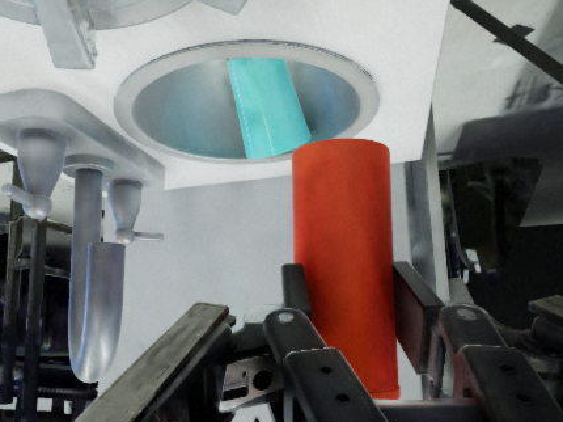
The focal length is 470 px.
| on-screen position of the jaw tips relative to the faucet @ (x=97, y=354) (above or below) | above |
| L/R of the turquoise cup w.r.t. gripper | left |
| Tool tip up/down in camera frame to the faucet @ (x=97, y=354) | down |
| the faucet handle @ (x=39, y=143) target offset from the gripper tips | left: 160 millimeters / up: 31 millimeters / forward: 127 millimeters |
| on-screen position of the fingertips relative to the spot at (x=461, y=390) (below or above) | above |
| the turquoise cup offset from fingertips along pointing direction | 174 millimeters |
